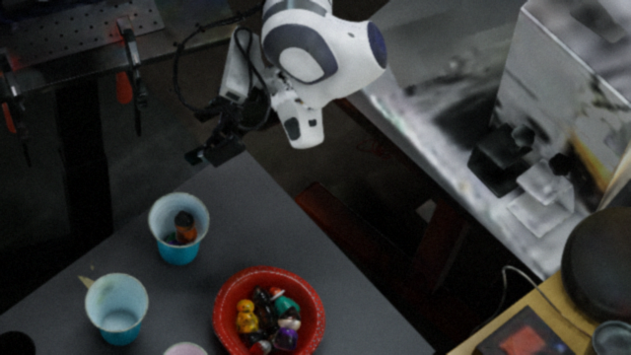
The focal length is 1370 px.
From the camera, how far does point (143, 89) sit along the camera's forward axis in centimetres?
224.0

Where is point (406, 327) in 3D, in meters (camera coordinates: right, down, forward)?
(0.150, 0.247, 2.247)

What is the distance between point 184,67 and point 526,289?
961 millimetres

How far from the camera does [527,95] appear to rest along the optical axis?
233.3cm

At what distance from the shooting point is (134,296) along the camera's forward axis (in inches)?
84.67

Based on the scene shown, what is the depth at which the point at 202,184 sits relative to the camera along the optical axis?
7.632ft

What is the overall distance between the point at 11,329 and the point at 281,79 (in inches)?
24.97

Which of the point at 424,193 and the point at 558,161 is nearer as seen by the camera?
the point at 558,161

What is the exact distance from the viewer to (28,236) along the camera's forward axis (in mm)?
3033

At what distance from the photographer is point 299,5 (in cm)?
183.5

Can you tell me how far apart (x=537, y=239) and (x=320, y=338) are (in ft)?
1.615

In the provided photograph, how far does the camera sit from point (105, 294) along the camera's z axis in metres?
2.148

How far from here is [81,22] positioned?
220.9cm

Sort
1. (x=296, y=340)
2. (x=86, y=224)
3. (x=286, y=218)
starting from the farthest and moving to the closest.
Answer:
(x=86, y=224)
(x=286, y=218)
(x=296, y=340)

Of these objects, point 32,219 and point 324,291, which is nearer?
point 324,291

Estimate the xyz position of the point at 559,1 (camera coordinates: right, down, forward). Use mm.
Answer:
(389, -281, 2177)

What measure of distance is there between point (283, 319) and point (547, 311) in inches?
17.52
